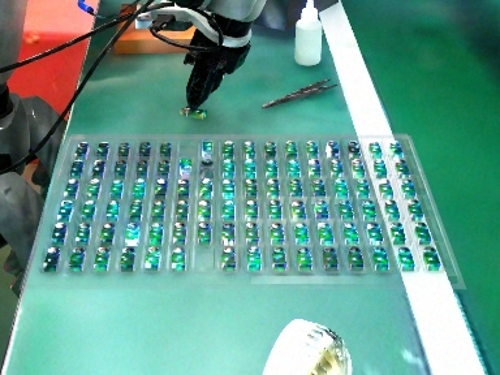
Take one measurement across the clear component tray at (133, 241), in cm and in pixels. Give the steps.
Actual size ≈ 40.4 cm
Opposite edges: (43, 212), (438, 211)
Size in the image = √((438 - 43)² + (212 - 211)²) = 395 px
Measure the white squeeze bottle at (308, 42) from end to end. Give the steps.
Actual size ≈ 6.1 cm
Opposite edges: (307, 66), (309, 22)
Size in the image = √((309 - 307)² + (66 - 22)²) = 44 px
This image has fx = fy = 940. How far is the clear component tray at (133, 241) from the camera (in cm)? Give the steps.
Depth = focal length · actual size / size in the image = 940 · 40.4 / 395 = 96.1 cm
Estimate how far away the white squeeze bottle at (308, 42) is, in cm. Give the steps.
Depth = focal length · actual size / size in the image = 940 · 6.1 / 44 = 130.3 cm
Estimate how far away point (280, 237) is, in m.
0.918
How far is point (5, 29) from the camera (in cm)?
115.5
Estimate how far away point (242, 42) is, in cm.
108.0
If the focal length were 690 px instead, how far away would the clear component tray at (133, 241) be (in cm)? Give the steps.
Depth = focal length · actual size / size in the image = 690 · 40.4 / 395 = 70.6 cm
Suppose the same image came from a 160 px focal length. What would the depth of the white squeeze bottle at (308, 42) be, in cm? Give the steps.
Depth = focal length · actual size / size in the image = 160 · 6.1 / 44 = 22.2 cm
